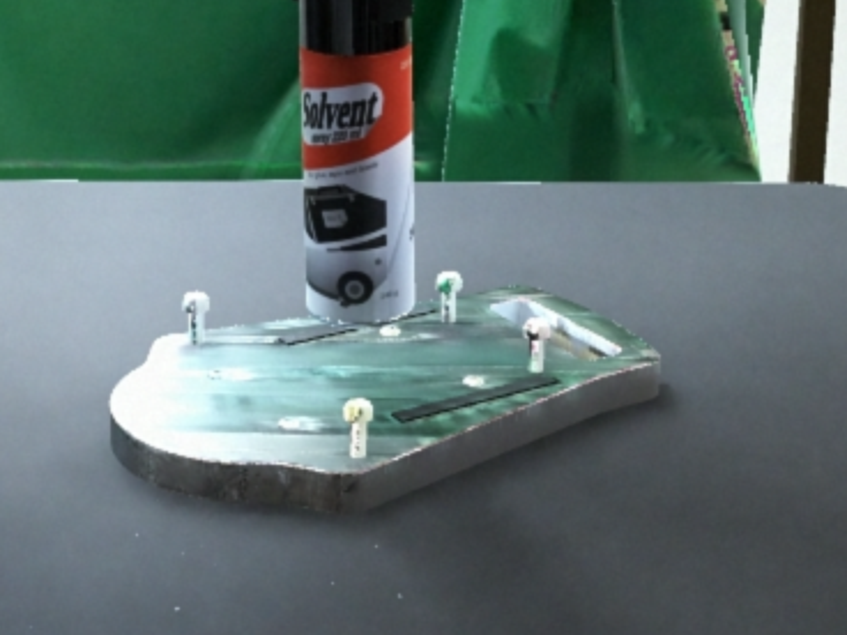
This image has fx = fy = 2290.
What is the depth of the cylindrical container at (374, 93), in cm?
112.4
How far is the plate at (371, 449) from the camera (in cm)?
115.3
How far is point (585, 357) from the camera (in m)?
1.205
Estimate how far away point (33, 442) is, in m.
1.109
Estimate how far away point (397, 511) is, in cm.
104.2
